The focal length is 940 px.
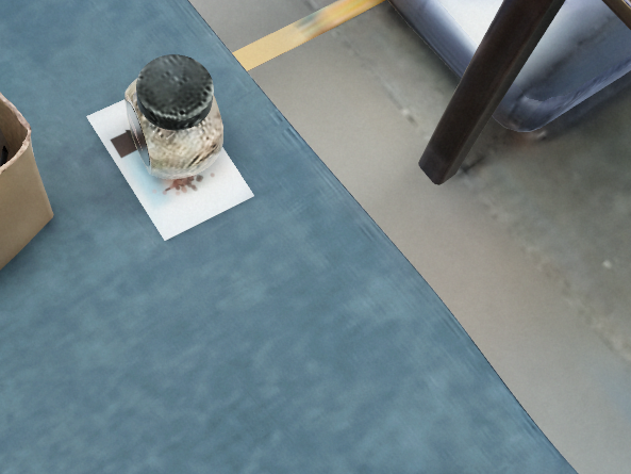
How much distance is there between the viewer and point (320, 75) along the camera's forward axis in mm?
1809

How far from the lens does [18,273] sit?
2.614 ft

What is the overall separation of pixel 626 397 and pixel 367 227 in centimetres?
96.9

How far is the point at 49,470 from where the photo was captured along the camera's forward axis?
0.739m

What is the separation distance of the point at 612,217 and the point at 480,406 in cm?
107.1

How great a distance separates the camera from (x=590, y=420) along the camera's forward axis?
162.2 cm

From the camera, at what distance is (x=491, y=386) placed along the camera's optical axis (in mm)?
823

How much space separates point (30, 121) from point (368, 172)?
0.960 metres

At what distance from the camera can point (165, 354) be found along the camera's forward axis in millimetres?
789

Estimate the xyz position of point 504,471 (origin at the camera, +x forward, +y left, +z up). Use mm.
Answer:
(795, -160, -198)

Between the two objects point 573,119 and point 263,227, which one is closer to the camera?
point 263,227

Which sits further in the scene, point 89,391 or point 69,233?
point 69,233

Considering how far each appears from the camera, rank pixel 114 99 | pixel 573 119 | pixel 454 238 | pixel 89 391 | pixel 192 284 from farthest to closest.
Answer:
pixel 573 119 > pixel 454 238 > pixel 114 99 > pixel 192 284 > pixel 89 391

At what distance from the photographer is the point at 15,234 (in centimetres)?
77.4

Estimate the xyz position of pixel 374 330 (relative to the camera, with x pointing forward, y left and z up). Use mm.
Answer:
(826, -51, -82)

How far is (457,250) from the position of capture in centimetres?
170.8

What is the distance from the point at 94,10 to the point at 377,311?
403 mm

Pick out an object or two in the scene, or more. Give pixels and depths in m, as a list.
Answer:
- glass jar (159, 156): 0.791 m
